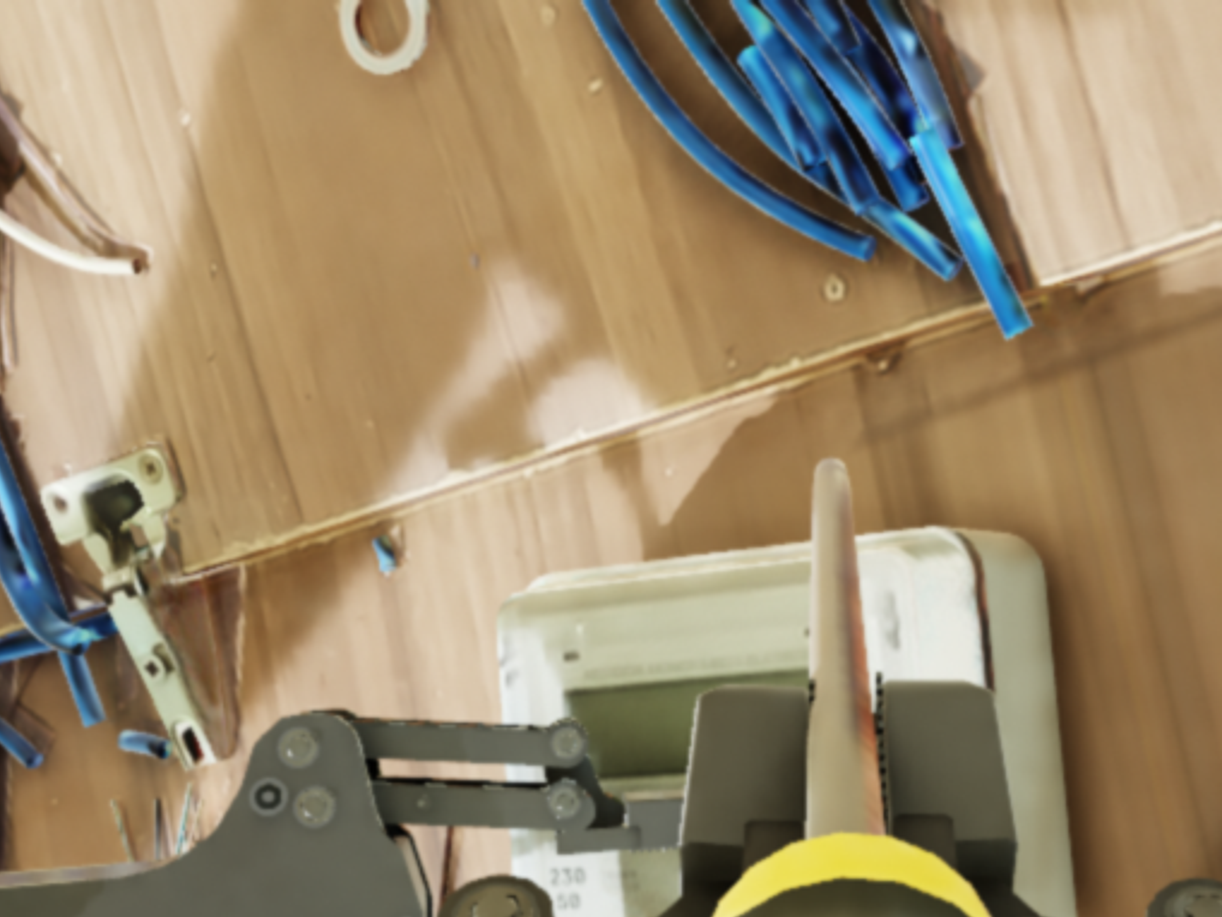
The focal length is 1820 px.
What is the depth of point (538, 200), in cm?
38.7
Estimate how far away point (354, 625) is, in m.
0.437
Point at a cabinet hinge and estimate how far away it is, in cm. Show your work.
Pixel: (99, 517)
Edges: (98, 463), (218, 762)
Size in the image = √((218 - 98)² + (762 - 463)²) = 322 px
Actual size ≈ 8.0 cm
Distance from the camera = focal length × actual size / size in the image = 1820 × 8.0 / 322 = 45.2 cm
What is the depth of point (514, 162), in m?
0.388
